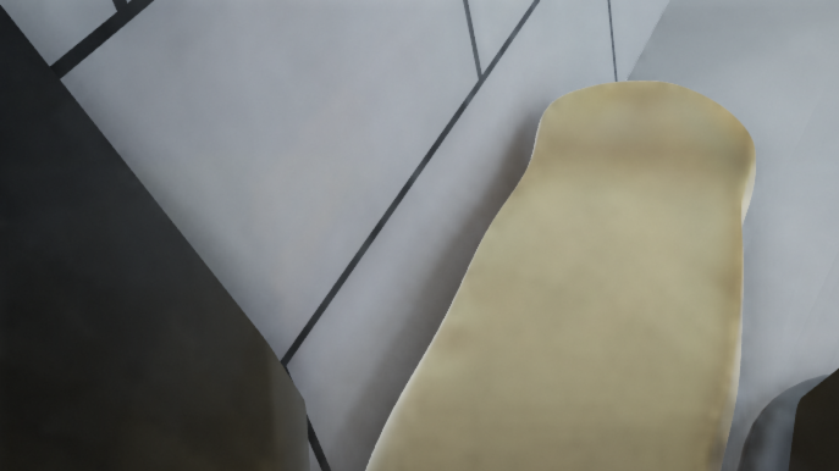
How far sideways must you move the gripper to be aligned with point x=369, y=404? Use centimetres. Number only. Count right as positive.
-1.9
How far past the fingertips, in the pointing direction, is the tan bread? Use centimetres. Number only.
0.6
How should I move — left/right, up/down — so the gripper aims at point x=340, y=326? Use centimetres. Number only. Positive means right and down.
-2.1, -0.6
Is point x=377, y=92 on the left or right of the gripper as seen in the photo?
left
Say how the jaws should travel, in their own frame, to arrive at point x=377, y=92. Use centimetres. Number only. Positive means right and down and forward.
-1.7, -2.9, 2.4
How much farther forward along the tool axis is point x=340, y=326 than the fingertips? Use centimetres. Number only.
1.5
